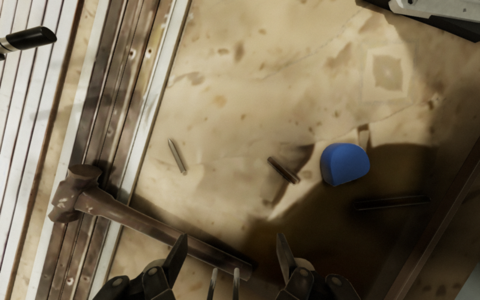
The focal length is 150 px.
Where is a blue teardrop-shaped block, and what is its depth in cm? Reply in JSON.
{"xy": [342, 168], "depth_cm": 22.3}
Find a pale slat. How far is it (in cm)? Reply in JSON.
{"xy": [83, 77], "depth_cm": 24.2}
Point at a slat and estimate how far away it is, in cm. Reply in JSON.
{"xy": [27, 69], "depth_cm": 24.2}
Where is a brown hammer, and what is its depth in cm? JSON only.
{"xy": [86, 193], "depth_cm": 23.1}
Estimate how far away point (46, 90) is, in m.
0.246
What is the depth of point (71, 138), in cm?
25.3
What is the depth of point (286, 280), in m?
0.110
